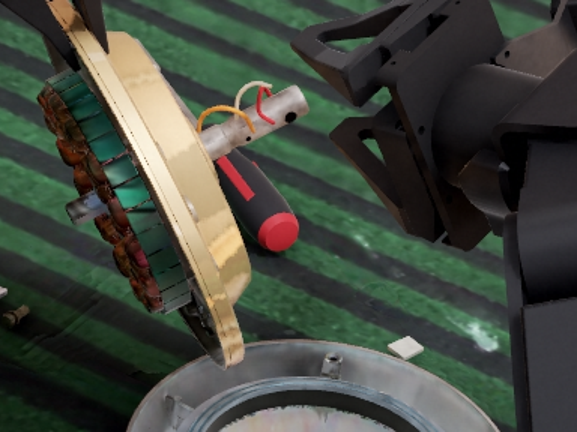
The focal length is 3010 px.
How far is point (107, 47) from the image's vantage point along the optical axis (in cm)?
138.1

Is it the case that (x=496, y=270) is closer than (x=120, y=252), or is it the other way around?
(x=120, y=252)

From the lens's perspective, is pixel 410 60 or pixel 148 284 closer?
pixel 410 60

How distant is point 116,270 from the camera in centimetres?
165.4

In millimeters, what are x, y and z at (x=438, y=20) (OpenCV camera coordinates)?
(66, -87, 1339)

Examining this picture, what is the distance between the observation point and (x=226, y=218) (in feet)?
4.542

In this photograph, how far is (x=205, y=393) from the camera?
60.68 inches

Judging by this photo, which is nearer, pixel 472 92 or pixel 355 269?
pixel 472 92

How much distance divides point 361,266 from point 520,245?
460 millimetres

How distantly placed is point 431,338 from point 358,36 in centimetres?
30.4

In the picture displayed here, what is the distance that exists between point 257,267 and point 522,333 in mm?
470

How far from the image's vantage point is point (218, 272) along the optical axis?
4.492 feet

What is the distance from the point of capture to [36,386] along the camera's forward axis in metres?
1.570

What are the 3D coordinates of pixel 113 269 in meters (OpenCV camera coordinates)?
(-0.096, 0.029, 1.655)

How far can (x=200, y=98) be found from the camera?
5.884ft

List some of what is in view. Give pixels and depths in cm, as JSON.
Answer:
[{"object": "brass coloured screw", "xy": [11, 320], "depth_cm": 159.8}, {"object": "round motor component", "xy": [160, 156], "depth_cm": 134.3}]

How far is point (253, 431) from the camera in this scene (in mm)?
1531

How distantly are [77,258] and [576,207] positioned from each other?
0.493 metres
